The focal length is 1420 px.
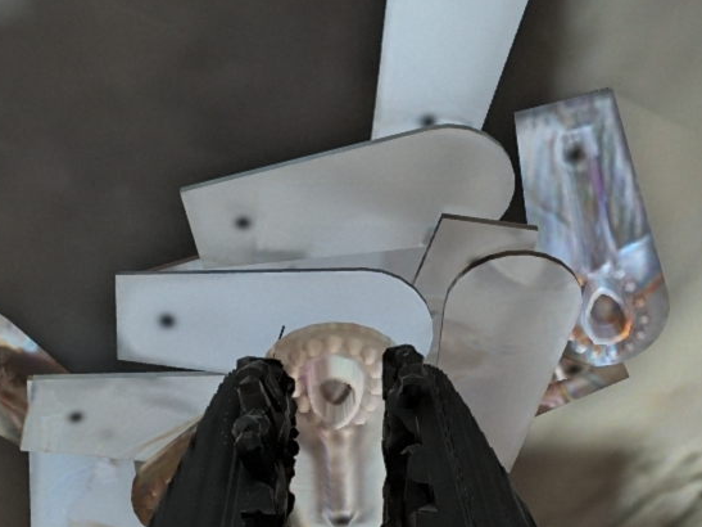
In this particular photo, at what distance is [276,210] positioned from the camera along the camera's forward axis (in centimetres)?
12.2

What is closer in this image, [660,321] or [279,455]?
[279,455]

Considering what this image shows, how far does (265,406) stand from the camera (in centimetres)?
9.9

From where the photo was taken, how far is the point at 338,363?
4.41 inches

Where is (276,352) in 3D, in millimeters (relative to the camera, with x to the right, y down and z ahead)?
(-6, 7, 112)

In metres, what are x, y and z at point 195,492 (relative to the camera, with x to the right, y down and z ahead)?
(-0.010, 0.015, 0.092)

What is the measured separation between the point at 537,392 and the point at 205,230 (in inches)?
1.36

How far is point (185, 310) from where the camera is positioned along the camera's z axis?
4.91 inches

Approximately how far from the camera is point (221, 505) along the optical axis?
9.1 cm

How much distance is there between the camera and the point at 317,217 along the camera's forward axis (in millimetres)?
123

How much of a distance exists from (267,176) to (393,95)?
0.012m

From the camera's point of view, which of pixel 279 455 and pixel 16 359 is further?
pixel 16 359

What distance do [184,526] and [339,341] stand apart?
0.027 metres

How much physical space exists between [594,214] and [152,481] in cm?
4.9

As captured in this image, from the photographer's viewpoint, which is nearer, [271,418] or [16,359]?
[271,418]

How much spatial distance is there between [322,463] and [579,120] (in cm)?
3.6

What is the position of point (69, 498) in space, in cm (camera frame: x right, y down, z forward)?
(-2.8, 2.3, 14.1)

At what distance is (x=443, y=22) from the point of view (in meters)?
0.114

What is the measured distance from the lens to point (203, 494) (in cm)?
9.2

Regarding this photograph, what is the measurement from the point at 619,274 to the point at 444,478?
42 millimetres

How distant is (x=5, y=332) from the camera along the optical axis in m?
0.133
